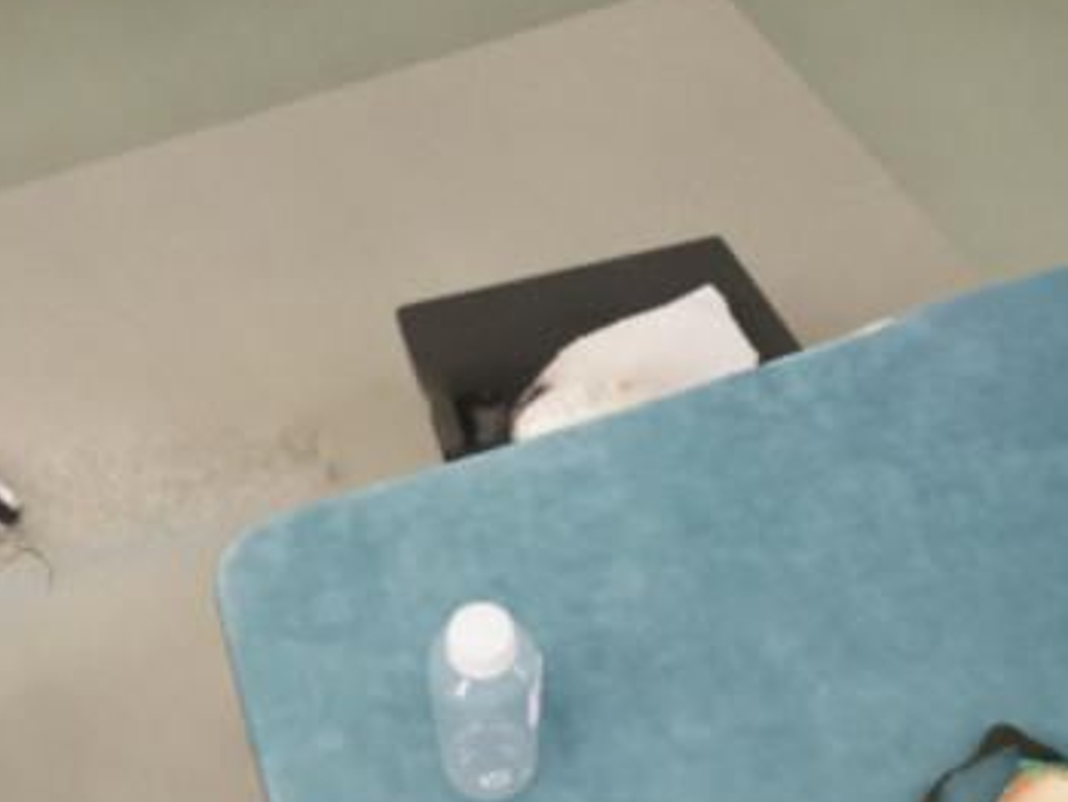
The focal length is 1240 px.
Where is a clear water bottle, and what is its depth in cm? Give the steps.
Location: (466, 717)
Edges: (432, 710), (537, 710)
Span in pixels = 537 - 432 = 105 px
Physical span ~ 5.6 cm
Distance = focal length * physical span / span in pixels = 1240 * 5.6 / 105 = 66.1 cm
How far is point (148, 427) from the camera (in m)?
2.02
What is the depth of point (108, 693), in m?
1.74
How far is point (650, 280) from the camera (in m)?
1.57
